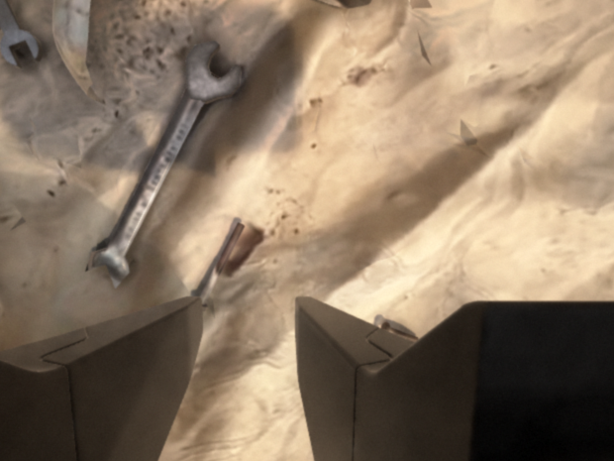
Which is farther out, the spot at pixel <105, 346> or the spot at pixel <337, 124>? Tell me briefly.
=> The spot at pixel <337, 124> is farther.
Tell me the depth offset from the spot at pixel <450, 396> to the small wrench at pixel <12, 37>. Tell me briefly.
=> Approximately 12.1 centimeters.
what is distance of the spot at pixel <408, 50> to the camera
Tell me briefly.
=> Its depth is about 17.0 centimeters.
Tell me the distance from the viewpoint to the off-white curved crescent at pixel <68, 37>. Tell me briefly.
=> 13.2 centimeters or so.
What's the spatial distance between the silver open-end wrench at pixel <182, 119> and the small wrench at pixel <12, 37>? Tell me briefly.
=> Close to 8.5 centimeters.
